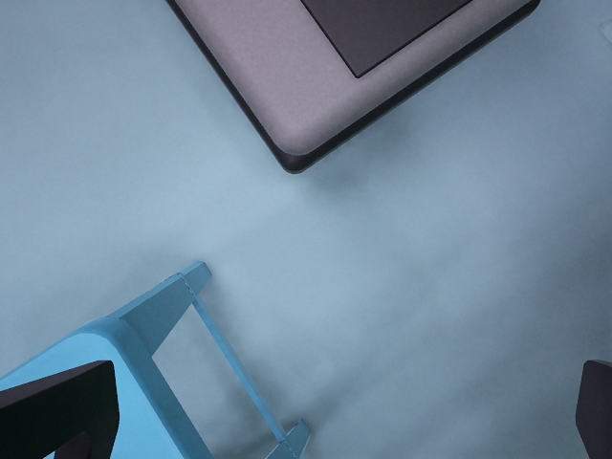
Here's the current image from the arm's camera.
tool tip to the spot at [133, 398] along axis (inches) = 13.6
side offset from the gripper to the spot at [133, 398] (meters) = 0.162 left
